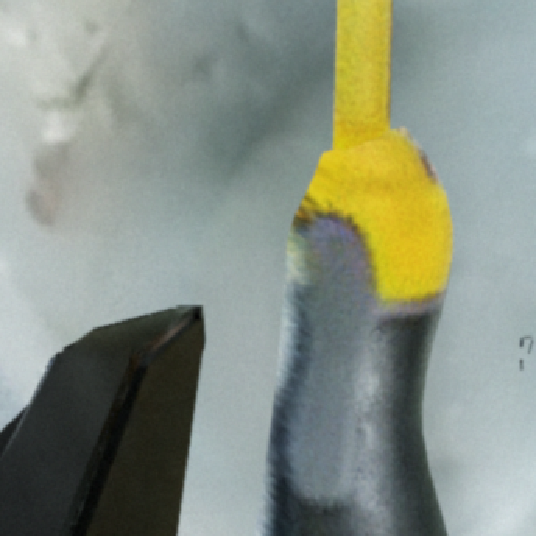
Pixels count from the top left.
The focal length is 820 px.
(1) Find the distance between the spot at pixel <491, 312> and the camera.
Solution: about 116 mm
(2) Is the target, the spot at pixel <491, 312>, left or right of where the fingers are?
Solution: right
